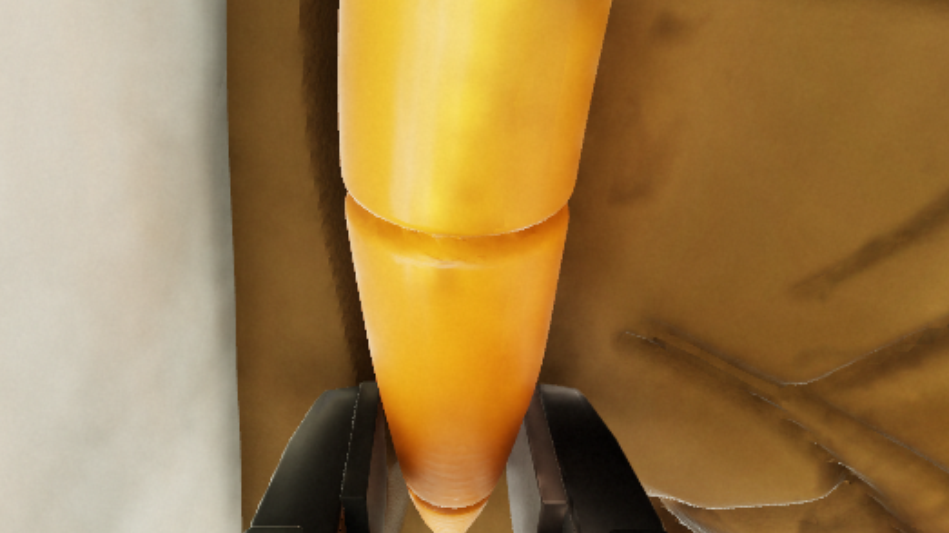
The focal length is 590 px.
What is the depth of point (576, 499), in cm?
8.4
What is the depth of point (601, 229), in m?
0.108
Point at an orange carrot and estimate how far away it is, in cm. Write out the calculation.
Pixel: (440, 267)
Edges: (339, 140), (576, 170)
Span in the image = √((576 - 339)² + (170 - 140)²) = 239 px
Real span ≈ 2.8 cm
Distance = focal length · real span / span in the image = 590 · 2.8 / 239 = 6.9 cm
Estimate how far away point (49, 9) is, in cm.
5.6
